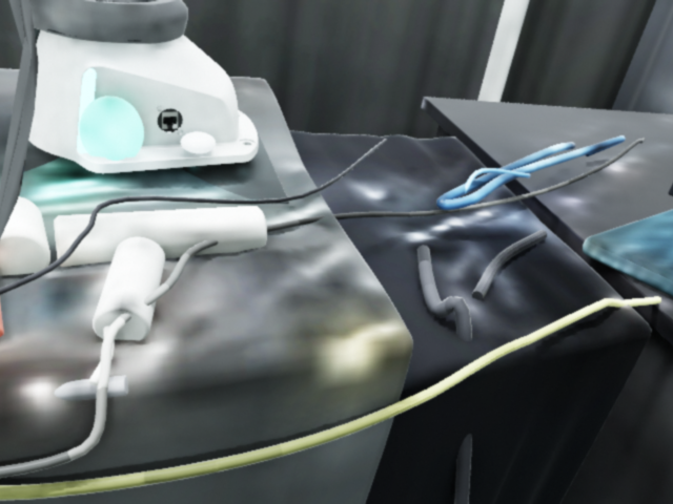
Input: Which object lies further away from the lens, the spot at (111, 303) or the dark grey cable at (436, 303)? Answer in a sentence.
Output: Of the spot at (111, 303) and the dark grey cable at (436, 303), the one sitting further away is the dark grey cable at (436, 303).
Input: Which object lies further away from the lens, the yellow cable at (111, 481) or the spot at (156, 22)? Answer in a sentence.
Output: Of the yellow cable at (111, 481) and the spot at (156, 22), the one sitting further away is the spot at (156, 22).
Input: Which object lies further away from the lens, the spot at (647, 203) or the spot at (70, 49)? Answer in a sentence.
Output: Of the spot at (647, 203) and the spot at (70, 49), the one sitting further away is the spot at (647, 203).
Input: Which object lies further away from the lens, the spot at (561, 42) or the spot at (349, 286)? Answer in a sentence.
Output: Of the spot at (561, 42) and the spot at (349, 286), the one sitting further away is the spot at (561, 42).
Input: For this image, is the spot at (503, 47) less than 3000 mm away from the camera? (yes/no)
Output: Yes
